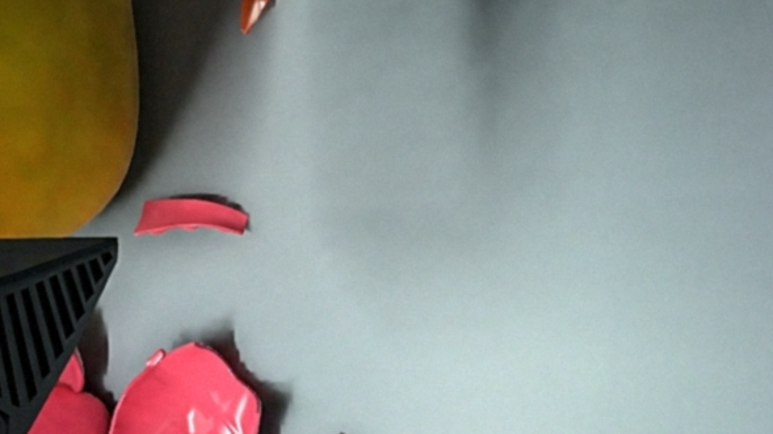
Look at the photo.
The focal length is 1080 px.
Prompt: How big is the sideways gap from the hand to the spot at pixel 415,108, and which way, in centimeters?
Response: 5.9 centimeters right

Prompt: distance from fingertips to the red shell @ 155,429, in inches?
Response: 5.2 inches

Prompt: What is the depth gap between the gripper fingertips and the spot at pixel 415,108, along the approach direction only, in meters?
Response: 0.088 meters

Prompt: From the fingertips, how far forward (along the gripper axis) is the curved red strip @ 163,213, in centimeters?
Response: 9.7 centimeters

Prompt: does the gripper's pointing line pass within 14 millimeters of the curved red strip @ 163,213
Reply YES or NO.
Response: NO

